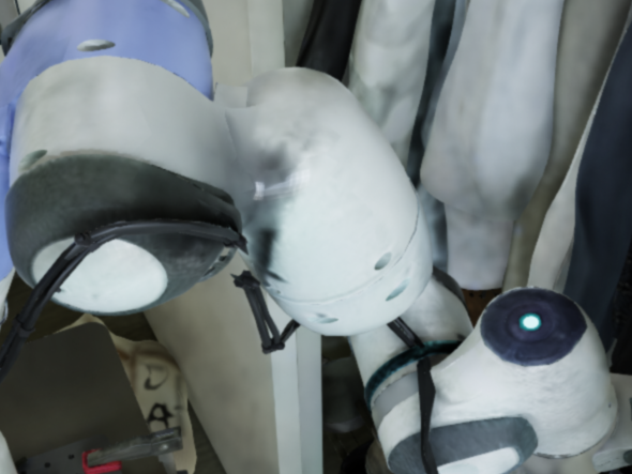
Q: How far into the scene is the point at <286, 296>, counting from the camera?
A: The scene depth at the point at <286, 296> is 74 cm.
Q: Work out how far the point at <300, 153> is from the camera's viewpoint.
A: The point at <300, 153> lies at roughly 67 cm from the camera.
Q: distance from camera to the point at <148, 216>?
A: The range from the camera to the point at <148, 216> is 61 cm.
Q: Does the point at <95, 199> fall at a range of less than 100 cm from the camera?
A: yes
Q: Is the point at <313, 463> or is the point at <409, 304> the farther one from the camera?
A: Of the point at <313, 463> and the point at <409, 304>, the more remote from the camera is the point at <313, 463>.
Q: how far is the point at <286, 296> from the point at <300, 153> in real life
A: The estimated distance from the point at <286, 296> to the point at <300, 153> is 11 cm.
